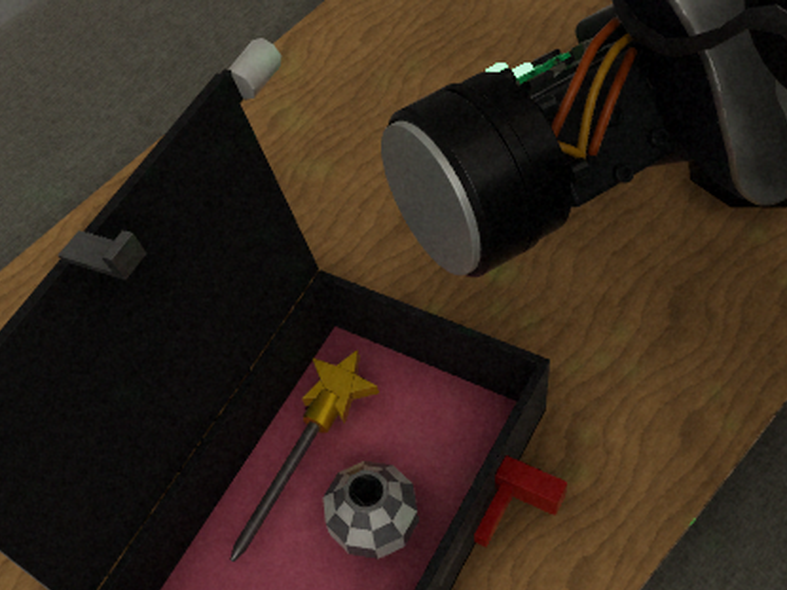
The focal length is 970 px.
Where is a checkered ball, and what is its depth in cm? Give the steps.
Pixel: (361, 520)
Endpoints: (363, 461), (378, 559)
Size in pixels = √((378 − 363)² + (559 − 461)²) = 99 px
Actual size ≈ 3.0 cm
Depth = focal length × actual size ÷ size in pixels = 970 × 3.0 ÷ 99 = 29.4 cm
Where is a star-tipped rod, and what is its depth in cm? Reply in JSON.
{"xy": [330, 386], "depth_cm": 33.3}
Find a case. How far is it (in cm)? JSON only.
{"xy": [156, 323], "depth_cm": 27.5}
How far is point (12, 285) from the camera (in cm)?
39.7
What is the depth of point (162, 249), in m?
0.270
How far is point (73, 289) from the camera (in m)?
0.247
